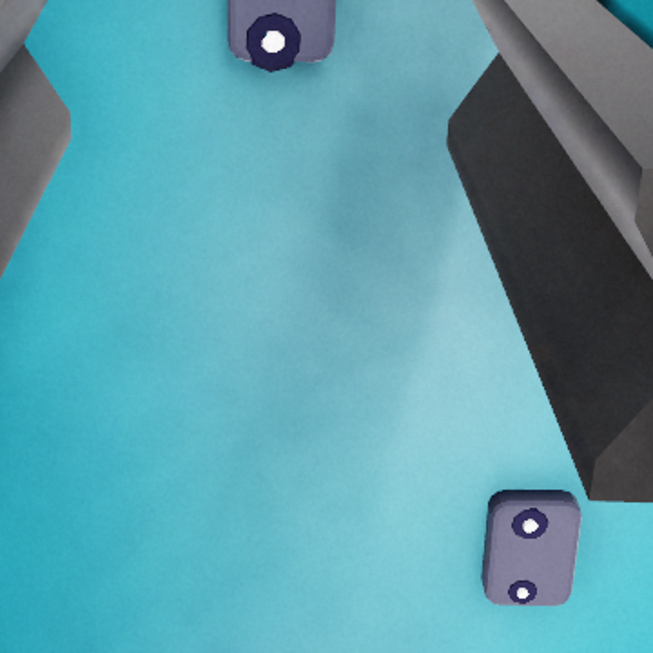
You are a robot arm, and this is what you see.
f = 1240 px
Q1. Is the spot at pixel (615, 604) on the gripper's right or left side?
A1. I'd say right.

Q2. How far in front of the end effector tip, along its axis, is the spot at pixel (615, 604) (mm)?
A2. It's 25 mm.

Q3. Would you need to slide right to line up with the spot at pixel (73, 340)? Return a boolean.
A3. False

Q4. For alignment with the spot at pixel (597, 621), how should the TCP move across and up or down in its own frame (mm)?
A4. It's 53 mm to the right and 94 mm down in the gripper's frame.

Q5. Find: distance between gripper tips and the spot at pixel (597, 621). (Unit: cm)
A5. 11.1 cm.

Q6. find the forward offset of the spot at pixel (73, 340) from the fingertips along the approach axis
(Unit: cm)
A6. 2.6 cm along the approach axis.

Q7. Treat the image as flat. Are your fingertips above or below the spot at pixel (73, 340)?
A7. The fingertips appear above the spot at pixel (73, 340) in the image.

